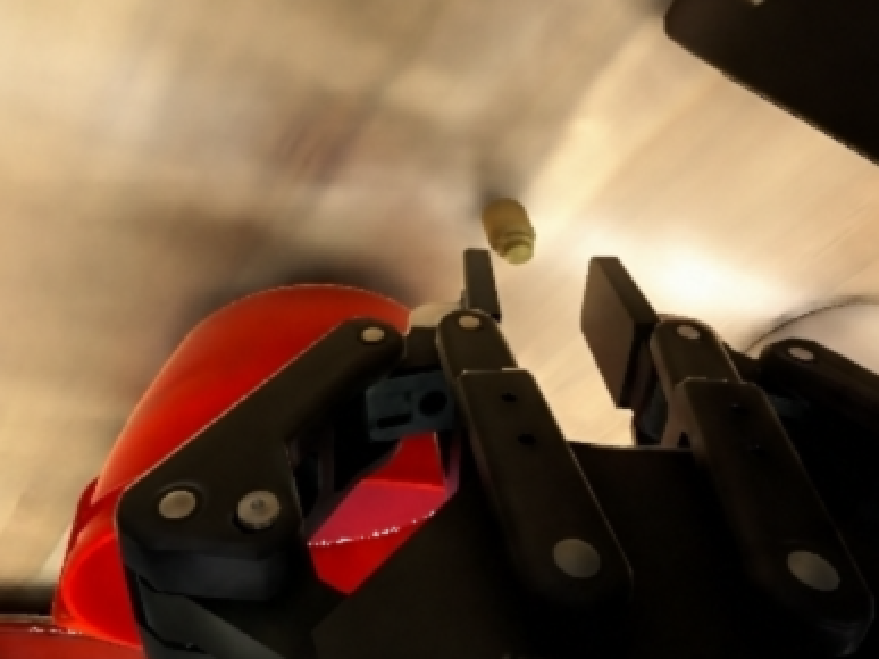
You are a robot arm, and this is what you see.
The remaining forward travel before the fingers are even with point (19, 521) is 53 millimetres.
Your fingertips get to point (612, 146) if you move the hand 26 millimetres to the right, 27 millimetres up and 40 millimetres forward.
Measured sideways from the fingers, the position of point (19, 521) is 215 millimetres to the left.
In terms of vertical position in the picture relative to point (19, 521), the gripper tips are further up.
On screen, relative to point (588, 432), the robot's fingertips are higher.
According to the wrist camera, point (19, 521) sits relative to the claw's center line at 154 millimetres down.
